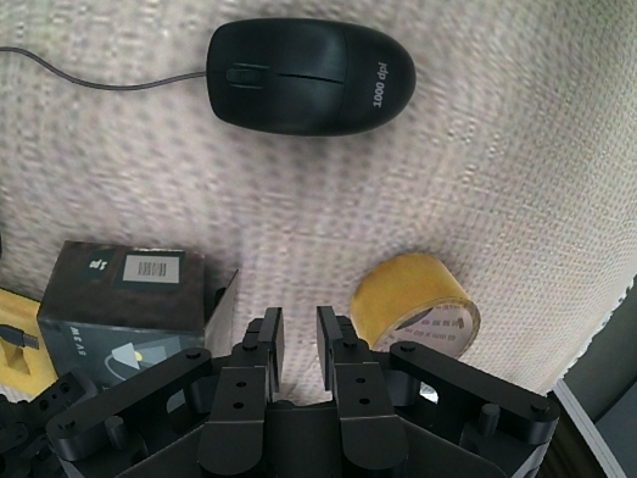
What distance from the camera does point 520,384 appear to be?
1.476 feet

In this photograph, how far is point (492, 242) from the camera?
0.275m

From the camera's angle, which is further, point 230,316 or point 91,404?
point 230,316

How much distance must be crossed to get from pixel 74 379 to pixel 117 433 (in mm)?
120

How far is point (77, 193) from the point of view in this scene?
0.186 metres

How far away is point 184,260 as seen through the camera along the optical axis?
8.36 inches

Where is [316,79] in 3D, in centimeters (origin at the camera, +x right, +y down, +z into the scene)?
(-0.1, -7.1, 14.7)

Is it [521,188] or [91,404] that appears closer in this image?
[91,404]

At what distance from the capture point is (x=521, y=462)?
60mm

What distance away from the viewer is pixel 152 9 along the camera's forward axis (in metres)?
0.144

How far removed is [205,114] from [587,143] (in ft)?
1.006

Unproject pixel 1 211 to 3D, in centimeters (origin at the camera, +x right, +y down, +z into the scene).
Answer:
(-22.0, -2.0, 17.6)

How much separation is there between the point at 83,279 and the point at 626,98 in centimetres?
45.8

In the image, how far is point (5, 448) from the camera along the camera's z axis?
0.318 ft

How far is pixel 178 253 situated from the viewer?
0.710 feet

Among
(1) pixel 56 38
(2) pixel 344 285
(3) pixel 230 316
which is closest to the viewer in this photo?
(1) pixel 56 38

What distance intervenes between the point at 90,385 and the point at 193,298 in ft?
0.260
